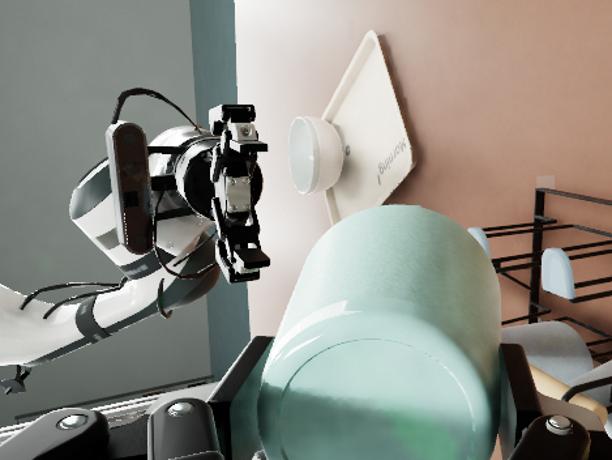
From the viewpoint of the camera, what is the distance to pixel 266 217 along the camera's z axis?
140.9cm

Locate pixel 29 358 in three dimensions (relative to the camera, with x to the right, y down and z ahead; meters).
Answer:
(-0.301, 0.144, 0.744)

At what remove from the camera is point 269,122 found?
4.318 ft

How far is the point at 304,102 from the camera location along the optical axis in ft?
3.602

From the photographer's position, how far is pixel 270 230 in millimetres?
1389

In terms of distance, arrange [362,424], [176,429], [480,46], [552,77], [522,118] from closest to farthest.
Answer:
[176,429]
[362,424]
[552,77]
[522,118]
[480,46]

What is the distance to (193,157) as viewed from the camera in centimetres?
57.6

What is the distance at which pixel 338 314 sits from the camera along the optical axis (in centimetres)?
13.6

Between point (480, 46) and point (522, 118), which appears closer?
point (522, 118)

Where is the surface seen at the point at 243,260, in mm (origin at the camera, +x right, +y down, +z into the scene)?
(-46, 24, 498)

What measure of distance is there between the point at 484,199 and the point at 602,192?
0.535ft

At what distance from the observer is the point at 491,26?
1.864ft

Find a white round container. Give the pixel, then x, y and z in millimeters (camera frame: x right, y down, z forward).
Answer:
(309, 156), at (13, -124, 1007)

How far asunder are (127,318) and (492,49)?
1.670 ft

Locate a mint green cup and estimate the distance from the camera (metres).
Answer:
[350,373], 0.136 metres

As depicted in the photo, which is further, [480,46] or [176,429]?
[480,46]

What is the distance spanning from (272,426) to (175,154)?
517 mm

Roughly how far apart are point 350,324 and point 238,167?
0.415 metres

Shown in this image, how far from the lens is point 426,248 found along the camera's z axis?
168 millimetres
